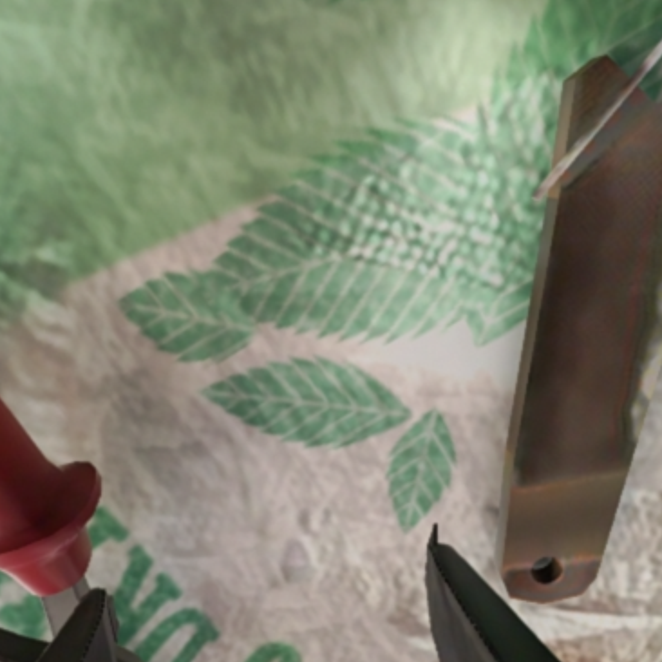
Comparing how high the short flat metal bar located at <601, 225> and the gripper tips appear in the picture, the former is higher.
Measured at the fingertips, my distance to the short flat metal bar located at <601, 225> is 4 inches.
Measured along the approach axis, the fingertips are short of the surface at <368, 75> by 2 inches.
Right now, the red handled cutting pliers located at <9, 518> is 2 inches from the gripper tips.
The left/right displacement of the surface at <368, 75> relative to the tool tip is 1 inch right.
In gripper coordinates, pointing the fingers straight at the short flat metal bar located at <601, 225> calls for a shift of 3 inches to the right and 2 inches up.
